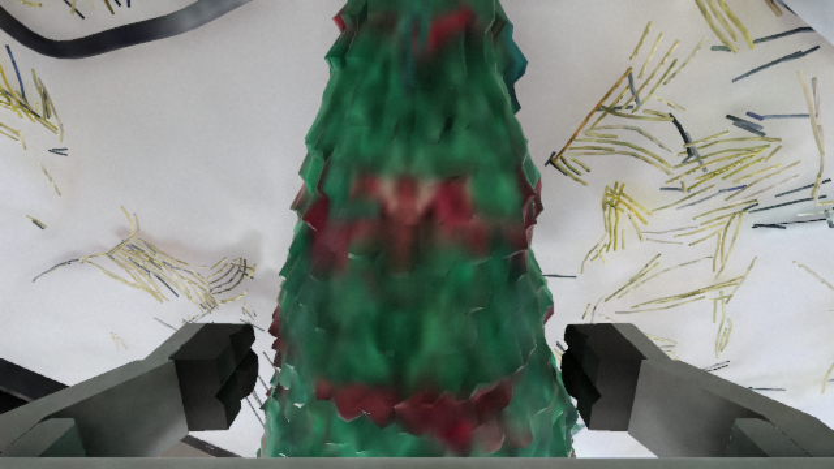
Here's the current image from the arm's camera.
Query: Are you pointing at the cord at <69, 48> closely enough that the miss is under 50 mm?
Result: Nope
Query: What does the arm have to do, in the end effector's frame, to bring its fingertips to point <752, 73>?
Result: Right 78 mm, then up 65 mm, then forward 9 mm
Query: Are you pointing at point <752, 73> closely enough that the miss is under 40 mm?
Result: Nope
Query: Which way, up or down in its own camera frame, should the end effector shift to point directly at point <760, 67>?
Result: Up
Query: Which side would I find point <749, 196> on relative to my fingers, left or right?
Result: Right
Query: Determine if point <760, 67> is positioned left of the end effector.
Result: Nope
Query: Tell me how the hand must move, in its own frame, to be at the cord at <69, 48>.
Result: Left 93 mm, then up 74 mm, then forward 29 mm
